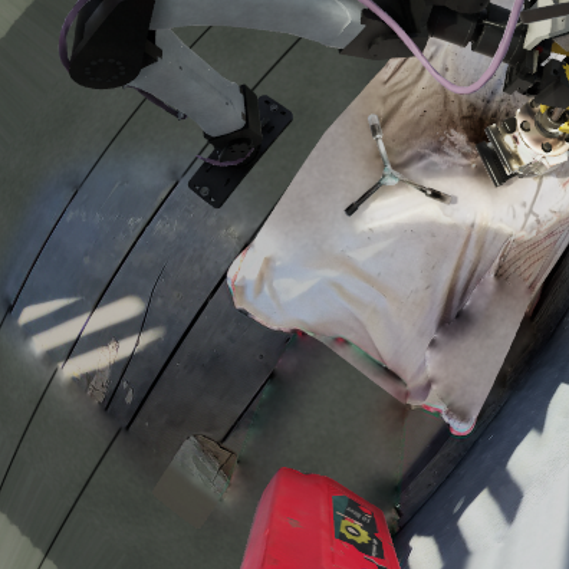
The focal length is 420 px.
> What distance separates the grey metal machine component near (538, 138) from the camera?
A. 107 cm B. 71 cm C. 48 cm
C
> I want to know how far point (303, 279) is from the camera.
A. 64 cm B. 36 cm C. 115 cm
A
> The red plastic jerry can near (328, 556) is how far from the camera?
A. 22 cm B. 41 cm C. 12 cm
B
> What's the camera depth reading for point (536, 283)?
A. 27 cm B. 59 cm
B
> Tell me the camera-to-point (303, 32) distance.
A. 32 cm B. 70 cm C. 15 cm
A
